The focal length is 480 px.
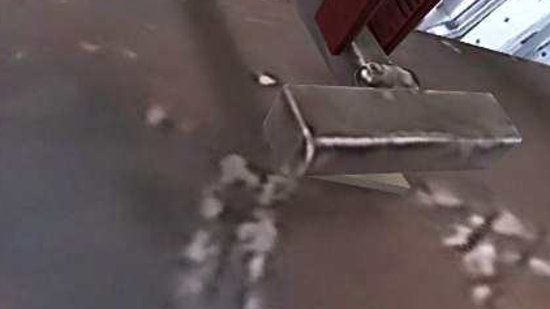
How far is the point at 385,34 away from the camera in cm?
20.3

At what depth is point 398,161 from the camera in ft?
0.587

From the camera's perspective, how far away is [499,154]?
199 millimetres

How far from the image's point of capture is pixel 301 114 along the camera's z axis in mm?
155

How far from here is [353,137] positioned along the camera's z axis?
0.158 metres

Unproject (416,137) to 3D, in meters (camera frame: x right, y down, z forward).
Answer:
(0.049, -0.007, 0.170)

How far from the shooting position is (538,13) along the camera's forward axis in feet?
4.976

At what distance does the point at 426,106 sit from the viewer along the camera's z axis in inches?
7.19

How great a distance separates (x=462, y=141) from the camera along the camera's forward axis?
0.180 meters

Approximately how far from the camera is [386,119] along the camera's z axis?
0.169 meters
